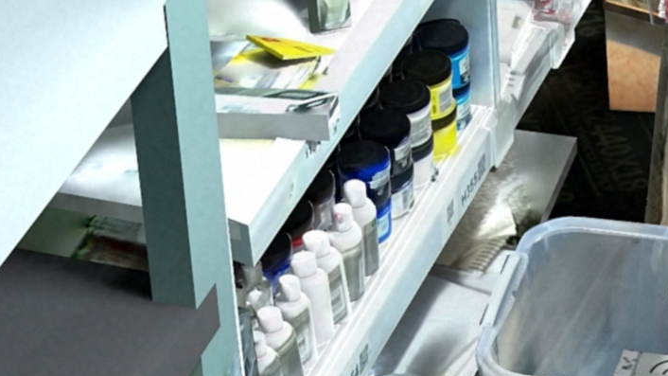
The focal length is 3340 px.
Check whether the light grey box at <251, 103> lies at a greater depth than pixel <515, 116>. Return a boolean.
false
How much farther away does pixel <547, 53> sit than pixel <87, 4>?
1.08 metres
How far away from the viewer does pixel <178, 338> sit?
2.87 metres
